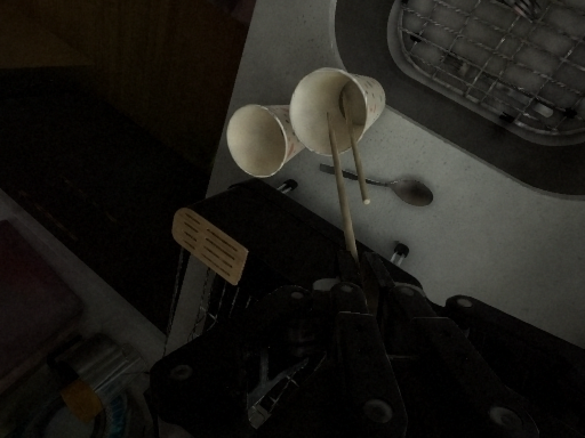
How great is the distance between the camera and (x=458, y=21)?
54.9cm

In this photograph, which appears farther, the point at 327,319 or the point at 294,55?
the point at 294,55

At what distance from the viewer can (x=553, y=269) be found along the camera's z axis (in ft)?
1.326

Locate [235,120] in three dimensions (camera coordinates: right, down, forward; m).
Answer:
(-0.070, -0.122, 0.423)

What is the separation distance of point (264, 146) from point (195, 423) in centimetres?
42.8

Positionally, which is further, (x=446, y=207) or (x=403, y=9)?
(x=403, y=9)

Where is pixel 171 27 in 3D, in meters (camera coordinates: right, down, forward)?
(-0.582, -0.923, 1.654)

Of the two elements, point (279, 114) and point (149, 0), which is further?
point (149, 0)

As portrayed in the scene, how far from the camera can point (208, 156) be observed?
1.870 m

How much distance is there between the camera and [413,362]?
0.092 m

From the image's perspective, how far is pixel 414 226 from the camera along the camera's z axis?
18.50 inches

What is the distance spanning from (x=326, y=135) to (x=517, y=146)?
1.053 feet

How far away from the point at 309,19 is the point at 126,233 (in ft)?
3.831

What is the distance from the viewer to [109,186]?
149.1 centimetres

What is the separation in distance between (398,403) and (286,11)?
1.581 feet

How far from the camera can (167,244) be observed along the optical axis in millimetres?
1368

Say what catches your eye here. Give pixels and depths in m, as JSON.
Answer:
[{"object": "metal sink grid", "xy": [573, 113], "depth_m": 0.501}, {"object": "stirrer", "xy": [347, 222], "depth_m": 0.189}, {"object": "slotted wooden block", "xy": [214, 254], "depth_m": 0.407}, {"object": "paper cup", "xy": [277, 142], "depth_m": 0.498}]

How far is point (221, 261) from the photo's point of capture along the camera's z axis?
403 mm
